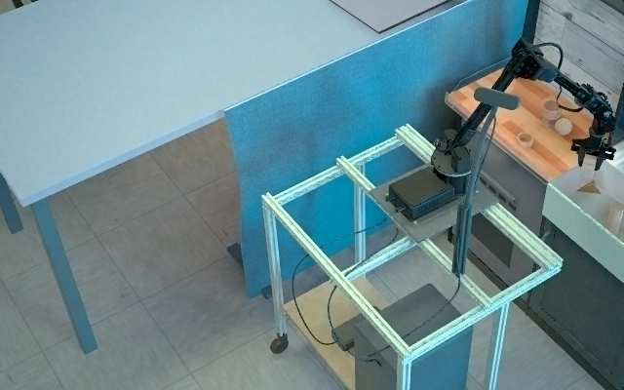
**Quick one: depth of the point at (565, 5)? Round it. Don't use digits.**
two hundred thirty-six centimetres

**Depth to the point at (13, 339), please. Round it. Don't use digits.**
two hundred seventy-one centimetres

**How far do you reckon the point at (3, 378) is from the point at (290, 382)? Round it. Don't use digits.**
seventy-eight centimetres

